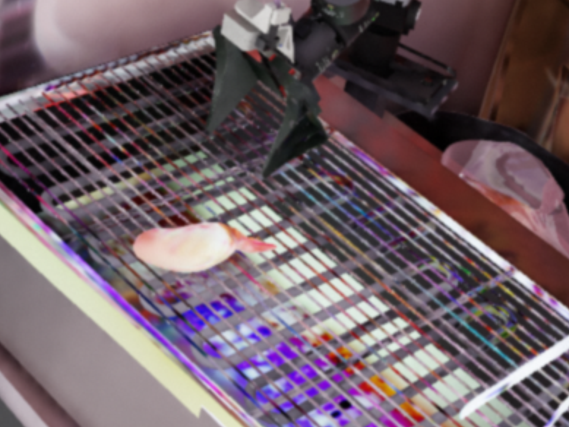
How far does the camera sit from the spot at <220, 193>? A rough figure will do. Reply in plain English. Measured from the camera, the spot at <220, 193> is 5 feet away.
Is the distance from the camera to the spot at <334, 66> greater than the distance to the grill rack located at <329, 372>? yes
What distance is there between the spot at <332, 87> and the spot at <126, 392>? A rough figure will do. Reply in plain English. The Euclidean distance from the spot at <332, 87> to the spot at <126, 392> measures 2 feet.
